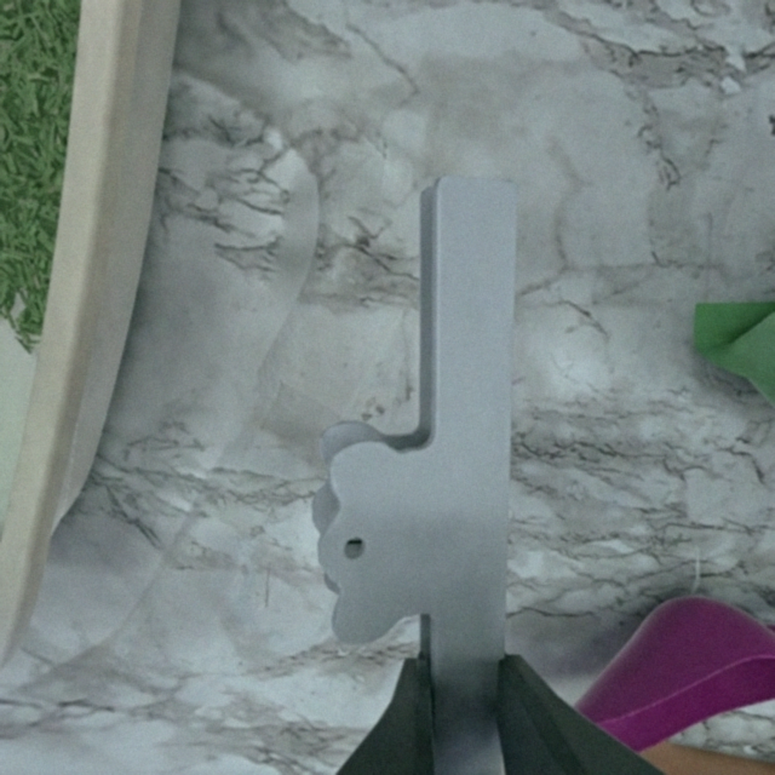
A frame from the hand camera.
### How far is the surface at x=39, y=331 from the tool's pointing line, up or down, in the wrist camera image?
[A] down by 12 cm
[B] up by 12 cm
[B] up by 12 cm

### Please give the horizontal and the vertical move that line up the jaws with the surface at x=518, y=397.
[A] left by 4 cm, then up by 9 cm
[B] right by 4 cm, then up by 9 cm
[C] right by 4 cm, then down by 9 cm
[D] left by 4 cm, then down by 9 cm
[B] right by 4 cm, then up by 9 cm

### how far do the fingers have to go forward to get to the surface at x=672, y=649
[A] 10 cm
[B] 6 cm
[A] 10 cm

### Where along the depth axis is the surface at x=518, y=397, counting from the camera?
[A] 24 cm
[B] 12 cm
[A] 24 cm

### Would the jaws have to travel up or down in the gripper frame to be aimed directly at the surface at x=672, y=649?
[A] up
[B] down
[B] down

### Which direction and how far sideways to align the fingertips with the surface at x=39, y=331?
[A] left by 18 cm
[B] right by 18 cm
[A] left by 18 cm

